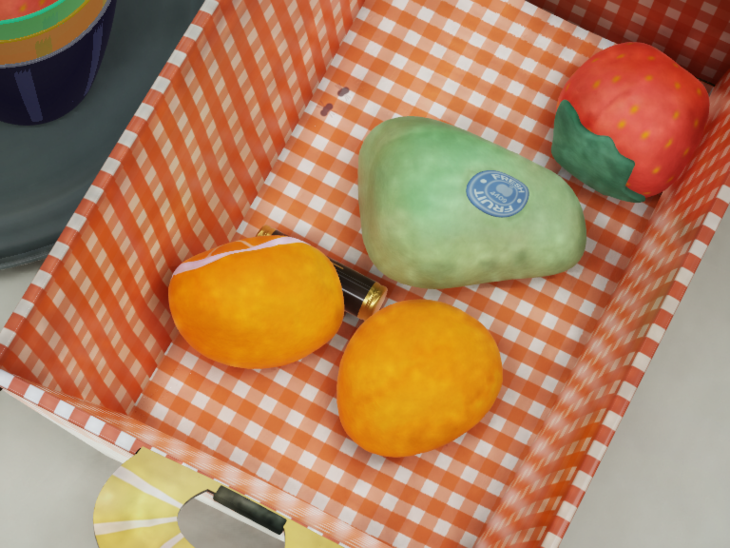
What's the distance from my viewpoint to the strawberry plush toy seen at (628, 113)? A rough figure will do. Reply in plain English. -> Depth: 73 centimetres.
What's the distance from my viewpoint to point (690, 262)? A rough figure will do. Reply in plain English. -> Depth: 67 centimetres.
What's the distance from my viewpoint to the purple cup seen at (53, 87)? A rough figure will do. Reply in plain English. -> Depth: 73 centimetres.
